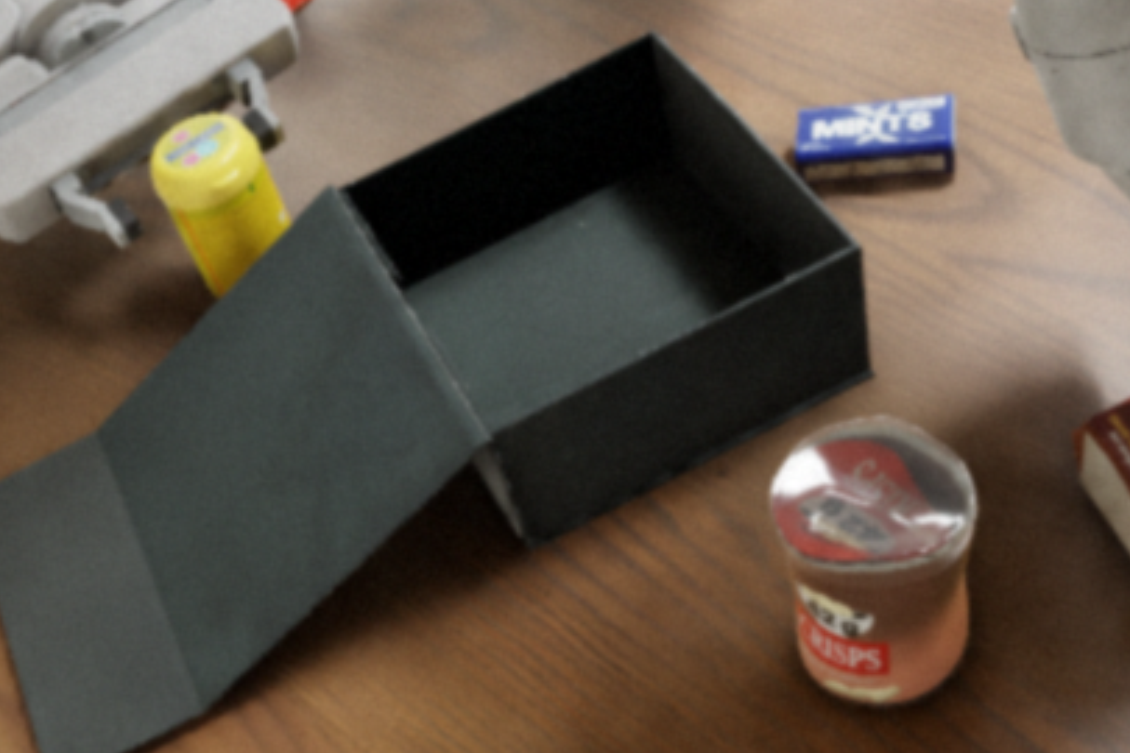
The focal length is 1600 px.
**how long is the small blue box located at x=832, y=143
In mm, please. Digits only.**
77

